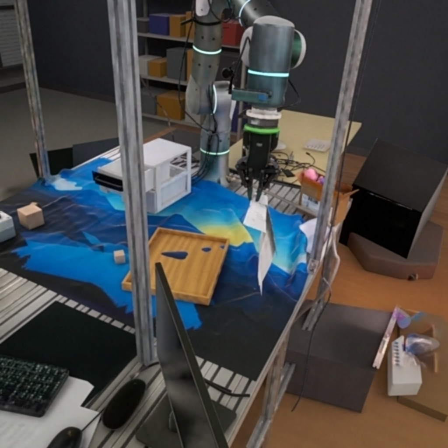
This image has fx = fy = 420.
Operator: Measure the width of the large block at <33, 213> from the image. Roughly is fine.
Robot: 9 centimetres
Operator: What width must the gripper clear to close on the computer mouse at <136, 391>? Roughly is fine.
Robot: 6 centimetres
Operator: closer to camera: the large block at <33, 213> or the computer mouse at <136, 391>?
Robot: the computer mouse
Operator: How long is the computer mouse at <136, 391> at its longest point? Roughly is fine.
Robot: 12 centimetres
